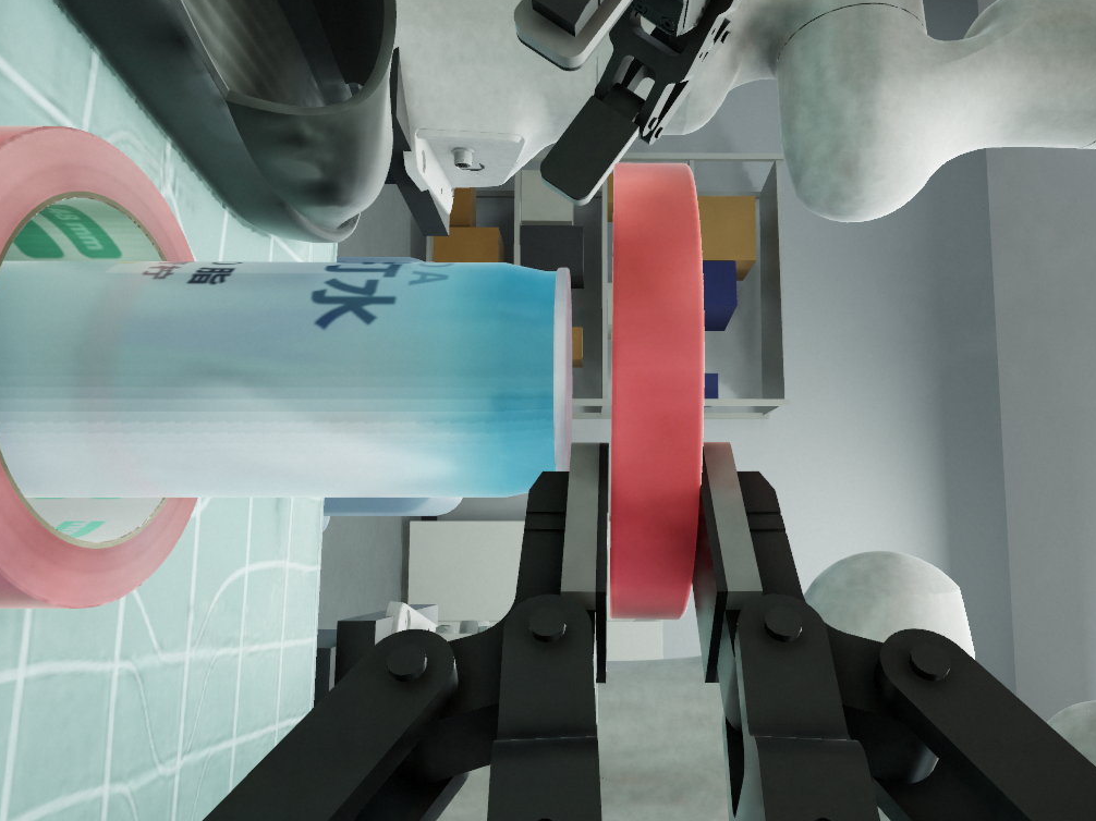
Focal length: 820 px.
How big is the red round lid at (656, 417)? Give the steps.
Actual size ≈ 8.5 cm
Edges: (655, 619), (659, 163)
Size in pixels = sqrt((659 - 655)^2 + (619 - 163)^2) = 456 px
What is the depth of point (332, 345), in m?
0.156
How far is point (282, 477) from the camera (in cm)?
16.6
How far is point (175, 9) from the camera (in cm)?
23.5
